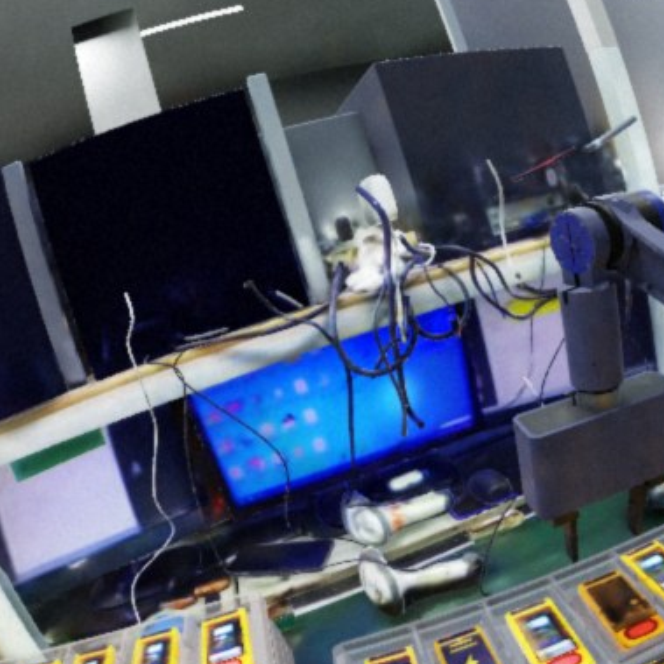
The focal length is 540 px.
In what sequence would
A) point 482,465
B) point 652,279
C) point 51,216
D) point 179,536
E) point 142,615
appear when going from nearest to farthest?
point 652,279 → point 51,216 → point 142,615 → point 179,536 → point 482,465

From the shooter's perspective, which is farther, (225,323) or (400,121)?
(400,121)

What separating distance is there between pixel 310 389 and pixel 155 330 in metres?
0.258

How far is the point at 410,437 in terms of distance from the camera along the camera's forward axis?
87.0 centimetres

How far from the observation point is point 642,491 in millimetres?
421

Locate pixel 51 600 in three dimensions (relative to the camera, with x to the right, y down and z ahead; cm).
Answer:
(-60.8, 54.8, 93.5)

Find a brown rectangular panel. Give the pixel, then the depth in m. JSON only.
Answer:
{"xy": [605, 598], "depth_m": 0.494}

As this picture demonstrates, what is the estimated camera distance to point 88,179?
0.665m

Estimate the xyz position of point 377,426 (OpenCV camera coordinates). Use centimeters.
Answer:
(7.4, 15.2, 85.5)

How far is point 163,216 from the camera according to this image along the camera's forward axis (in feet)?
2.265

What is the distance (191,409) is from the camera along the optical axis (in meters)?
0.790

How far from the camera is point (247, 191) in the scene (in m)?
0.711

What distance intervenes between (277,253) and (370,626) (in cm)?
51.8

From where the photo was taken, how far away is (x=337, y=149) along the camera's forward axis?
2.901 feet

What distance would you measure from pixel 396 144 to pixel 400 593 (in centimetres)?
63.6

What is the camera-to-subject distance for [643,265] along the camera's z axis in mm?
352

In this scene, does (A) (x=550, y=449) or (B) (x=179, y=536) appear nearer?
(A) (x=550, y=449)

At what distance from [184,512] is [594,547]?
0.635 m
